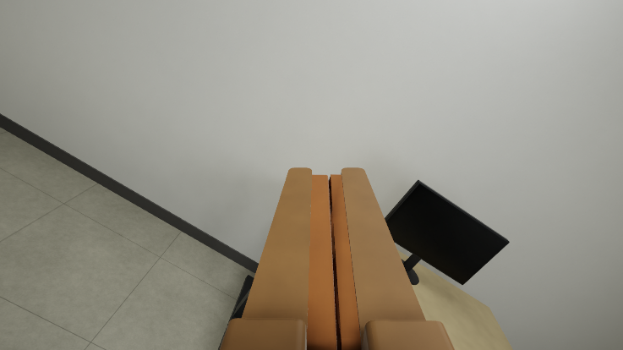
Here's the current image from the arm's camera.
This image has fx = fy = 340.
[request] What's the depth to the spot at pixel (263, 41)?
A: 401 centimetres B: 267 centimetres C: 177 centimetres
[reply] C
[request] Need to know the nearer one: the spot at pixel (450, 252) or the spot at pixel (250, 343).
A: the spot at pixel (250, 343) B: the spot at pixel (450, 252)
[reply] A
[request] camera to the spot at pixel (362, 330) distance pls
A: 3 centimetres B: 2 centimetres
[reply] A
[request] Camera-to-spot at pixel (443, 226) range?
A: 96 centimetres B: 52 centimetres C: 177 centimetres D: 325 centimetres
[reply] C
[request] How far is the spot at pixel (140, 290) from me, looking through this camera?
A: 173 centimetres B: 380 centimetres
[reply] A
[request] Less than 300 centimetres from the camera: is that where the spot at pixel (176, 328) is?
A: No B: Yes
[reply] B
